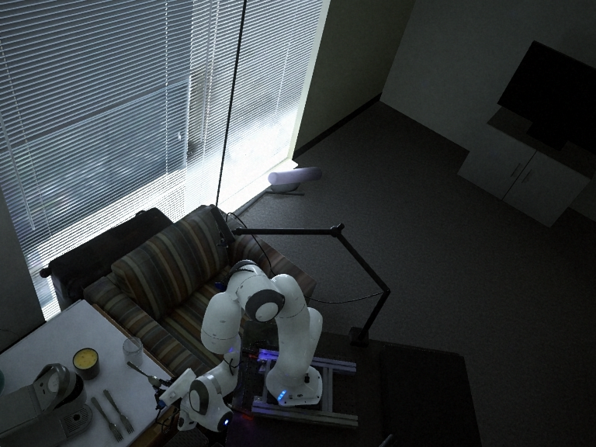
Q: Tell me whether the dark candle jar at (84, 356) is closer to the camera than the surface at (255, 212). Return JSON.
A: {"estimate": true}
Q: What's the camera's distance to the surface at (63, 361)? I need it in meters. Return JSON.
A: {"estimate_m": 1.87}
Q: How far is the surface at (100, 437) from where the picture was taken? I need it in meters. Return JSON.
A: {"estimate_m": 1.71}
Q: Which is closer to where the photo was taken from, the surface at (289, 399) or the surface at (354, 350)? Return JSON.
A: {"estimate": "surface at (289, 399)"}
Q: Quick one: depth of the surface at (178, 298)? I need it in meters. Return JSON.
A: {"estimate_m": 2.36}
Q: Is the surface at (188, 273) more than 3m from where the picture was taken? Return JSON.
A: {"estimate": false}
